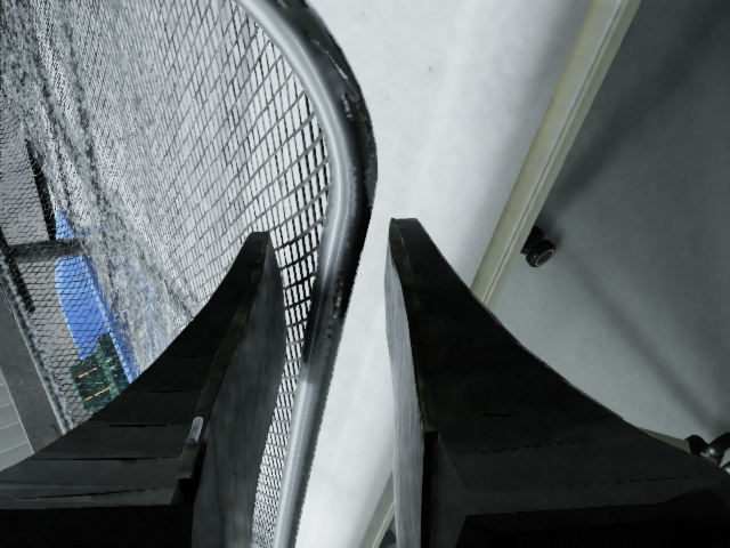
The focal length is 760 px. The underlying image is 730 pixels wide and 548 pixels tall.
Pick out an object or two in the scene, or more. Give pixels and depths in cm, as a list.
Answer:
- silver mesh rack (278, 21): 7.7 cm

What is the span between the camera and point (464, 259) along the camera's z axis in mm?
180

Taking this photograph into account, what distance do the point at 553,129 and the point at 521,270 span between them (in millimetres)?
1166

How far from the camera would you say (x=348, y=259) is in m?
0.099

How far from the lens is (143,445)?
0.237ft

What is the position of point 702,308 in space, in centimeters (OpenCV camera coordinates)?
(48.8, 5.0, 110.5)

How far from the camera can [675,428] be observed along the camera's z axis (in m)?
1.229

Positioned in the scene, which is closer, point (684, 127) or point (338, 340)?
point (338, 340)

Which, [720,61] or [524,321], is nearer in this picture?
[720,61]

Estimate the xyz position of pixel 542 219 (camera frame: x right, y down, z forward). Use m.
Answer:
(0.311, -0.095, 1.341)

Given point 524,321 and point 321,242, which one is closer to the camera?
point 321,242

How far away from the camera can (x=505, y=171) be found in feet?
0.522

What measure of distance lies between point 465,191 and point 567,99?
143mm

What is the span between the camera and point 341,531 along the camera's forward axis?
31.0cm

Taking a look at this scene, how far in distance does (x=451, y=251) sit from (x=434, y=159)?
0.027m

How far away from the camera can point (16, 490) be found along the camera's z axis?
0.198ft

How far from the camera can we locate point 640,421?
129.6cm

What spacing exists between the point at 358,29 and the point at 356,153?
8.5 centimetres
